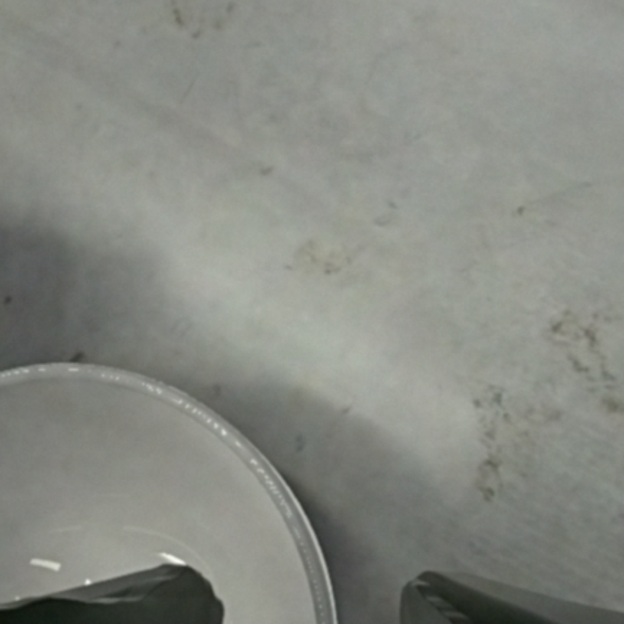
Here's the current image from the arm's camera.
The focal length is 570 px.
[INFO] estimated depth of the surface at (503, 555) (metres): 0.135
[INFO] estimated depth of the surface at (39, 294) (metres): 0.183
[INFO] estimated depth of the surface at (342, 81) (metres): 0.186
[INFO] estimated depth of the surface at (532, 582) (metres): 0.131
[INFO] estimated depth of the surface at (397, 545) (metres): 0.140
